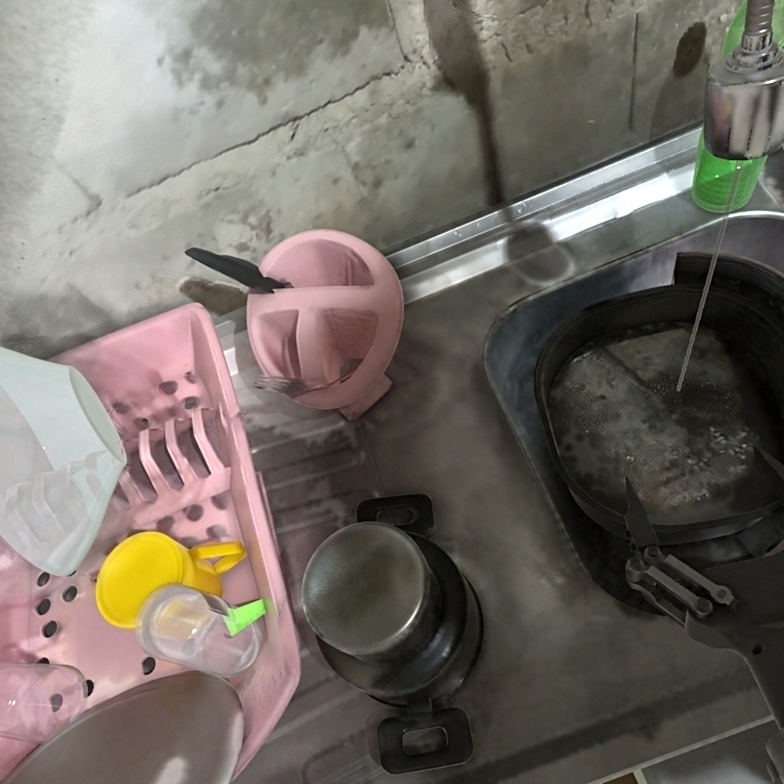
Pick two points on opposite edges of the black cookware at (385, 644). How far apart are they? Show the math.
True size ≈ 12.9 cm
Opposite edges: (333, 670), (478, 600)
Size in the image = √((478 − 333)² + (670 − 600)²) = 161 px
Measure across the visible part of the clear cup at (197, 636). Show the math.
True size ≈ 5.8 cm
Opposite edges: (192, 668), (206, 593)
Size in the image = √((206 − 192)² + (668 − 593)²) = 76 px
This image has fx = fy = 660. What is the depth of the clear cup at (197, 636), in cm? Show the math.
Distance = focal length × true size / size in the image = 660 × 5.8 / 76 = 50.4 cm
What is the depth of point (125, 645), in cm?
59.8
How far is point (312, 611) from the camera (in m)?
0.440
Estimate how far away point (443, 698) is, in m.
0.531
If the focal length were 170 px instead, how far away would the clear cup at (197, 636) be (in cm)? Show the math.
Distance = focal length × true size / size in the image = 170 × 5.8 / 76 = 13.0 cm
